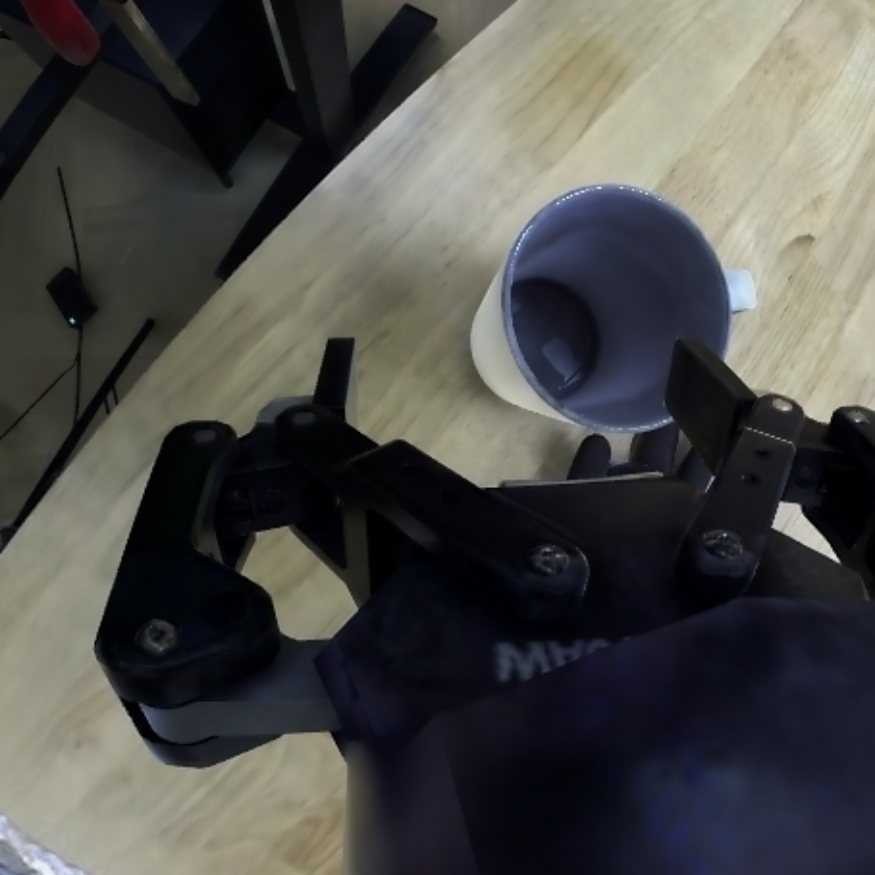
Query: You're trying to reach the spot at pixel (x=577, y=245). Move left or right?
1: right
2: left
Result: 1
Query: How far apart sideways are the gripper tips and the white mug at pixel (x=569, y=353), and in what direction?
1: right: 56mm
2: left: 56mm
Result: 1
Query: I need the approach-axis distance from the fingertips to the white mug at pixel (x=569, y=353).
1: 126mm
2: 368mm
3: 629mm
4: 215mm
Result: 1
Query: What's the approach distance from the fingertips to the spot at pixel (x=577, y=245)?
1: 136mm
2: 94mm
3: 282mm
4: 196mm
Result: 2
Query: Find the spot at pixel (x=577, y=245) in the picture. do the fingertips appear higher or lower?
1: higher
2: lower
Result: 2
